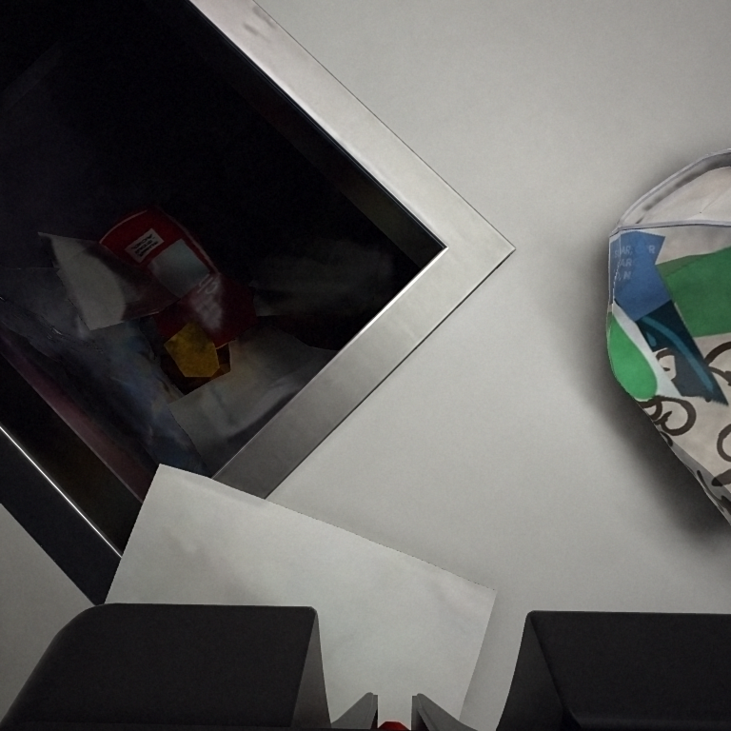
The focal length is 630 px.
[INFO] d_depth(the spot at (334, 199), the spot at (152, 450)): 15.1 cm
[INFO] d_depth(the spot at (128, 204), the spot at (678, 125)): 47.9 cm
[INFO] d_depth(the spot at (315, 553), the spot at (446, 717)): 9.4 cm
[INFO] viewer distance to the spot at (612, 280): 20.2 cm
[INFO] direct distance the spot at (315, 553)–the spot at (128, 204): 60.3 cm
